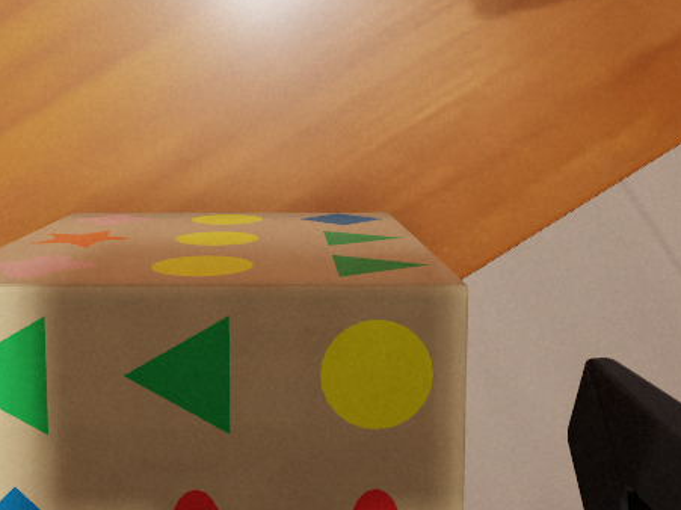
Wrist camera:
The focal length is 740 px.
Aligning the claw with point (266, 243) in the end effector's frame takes 0.002 m to the right and 0.016 m up.
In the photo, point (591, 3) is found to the right of the gripper.
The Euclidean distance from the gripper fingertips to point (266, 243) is 0.020 m.
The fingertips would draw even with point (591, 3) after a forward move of 0.056 m.
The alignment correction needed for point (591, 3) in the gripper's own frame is 0.056 m to the right and 0.035 m up.
